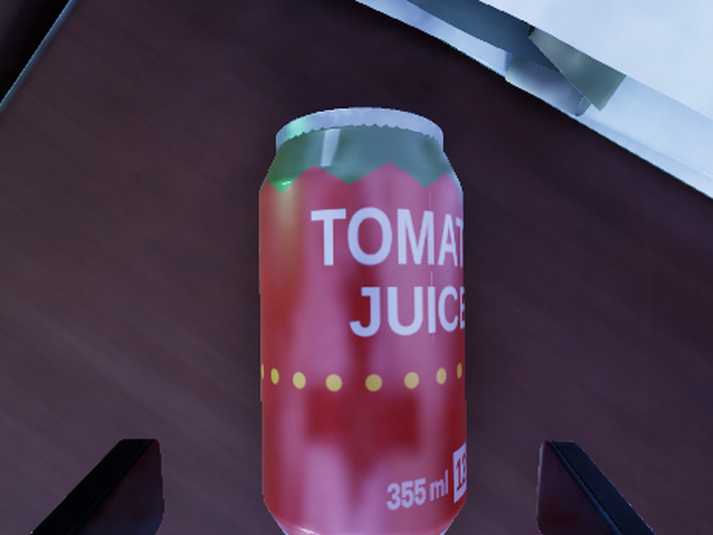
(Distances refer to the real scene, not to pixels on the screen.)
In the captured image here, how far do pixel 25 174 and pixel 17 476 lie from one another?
124mm

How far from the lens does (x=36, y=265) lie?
181mm

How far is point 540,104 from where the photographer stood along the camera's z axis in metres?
0.178

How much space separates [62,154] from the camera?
0.601 feet

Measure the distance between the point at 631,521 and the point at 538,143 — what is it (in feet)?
0.472

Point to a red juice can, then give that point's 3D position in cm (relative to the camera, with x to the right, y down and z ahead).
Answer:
(355, 388), at (0.0, 3.1, 11.0)

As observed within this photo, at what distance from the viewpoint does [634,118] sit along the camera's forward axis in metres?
0.161

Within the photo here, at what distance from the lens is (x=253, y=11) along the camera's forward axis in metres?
0.184

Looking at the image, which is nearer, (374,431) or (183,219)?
(374,431)

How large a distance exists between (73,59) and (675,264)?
0.841ft

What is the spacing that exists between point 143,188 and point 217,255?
0.041 meters

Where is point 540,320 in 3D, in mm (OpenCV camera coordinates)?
(73, 22, 174)

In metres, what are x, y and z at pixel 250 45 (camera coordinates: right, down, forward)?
(-0.043, -0.089, 0.183)

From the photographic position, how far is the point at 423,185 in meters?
0.118

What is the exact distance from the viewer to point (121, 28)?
185mm

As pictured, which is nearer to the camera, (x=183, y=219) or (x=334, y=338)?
(x=334, y=338)

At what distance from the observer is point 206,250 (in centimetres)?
17.9
